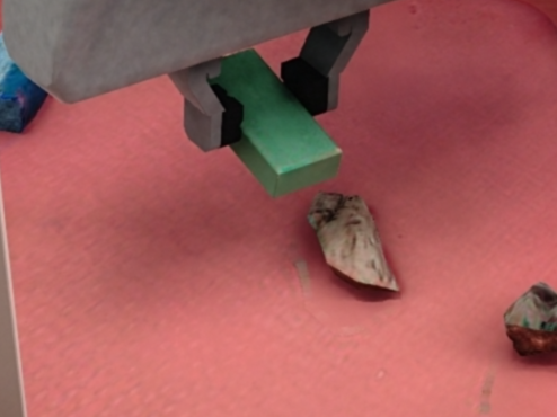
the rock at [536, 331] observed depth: 1.20 meters
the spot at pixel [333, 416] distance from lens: 1.20 meters
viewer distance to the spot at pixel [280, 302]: 1.25 meters
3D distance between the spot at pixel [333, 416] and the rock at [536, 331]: 0.08 meters
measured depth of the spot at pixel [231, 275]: 1.26 meters
